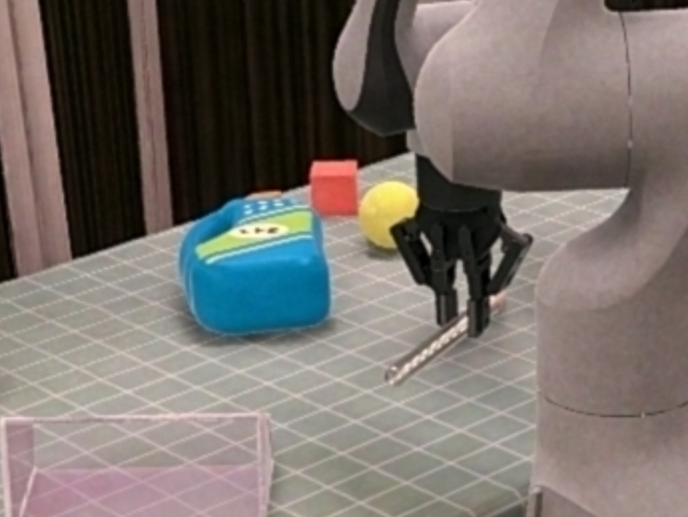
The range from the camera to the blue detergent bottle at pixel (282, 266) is 6ft.
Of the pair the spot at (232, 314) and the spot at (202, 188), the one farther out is the spot at (202, 188).
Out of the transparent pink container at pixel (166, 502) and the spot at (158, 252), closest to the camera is the transparent pink container at pixel (166, 502).
